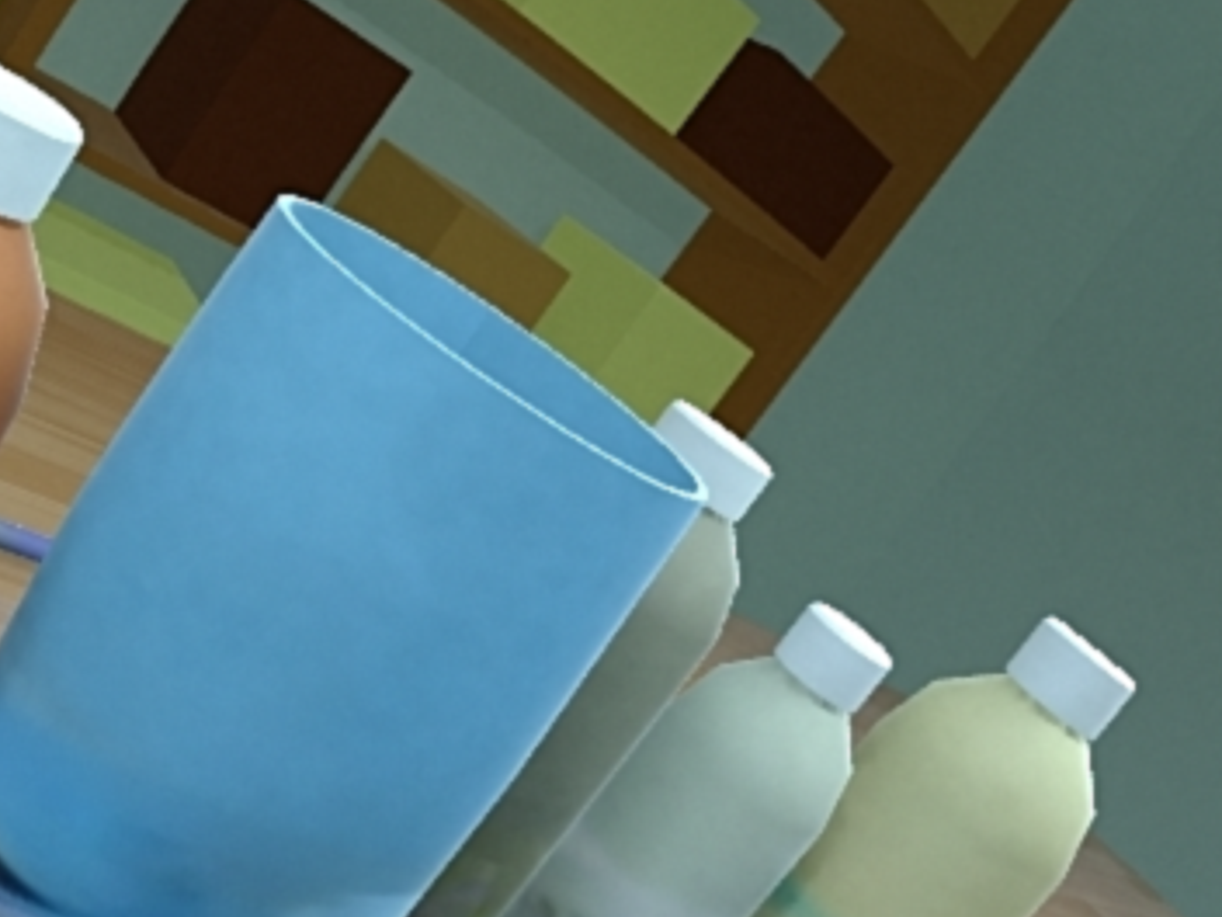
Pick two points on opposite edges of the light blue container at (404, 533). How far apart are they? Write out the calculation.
Actual span ≈ 12.4 cm
Edge pixels: (59, 525), (482, 818)
Span in the image = √((482 - 59)² + (818 - 525)²) = 515 px
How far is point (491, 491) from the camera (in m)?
0.275
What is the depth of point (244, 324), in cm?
28.3
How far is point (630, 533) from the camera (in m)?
0.298
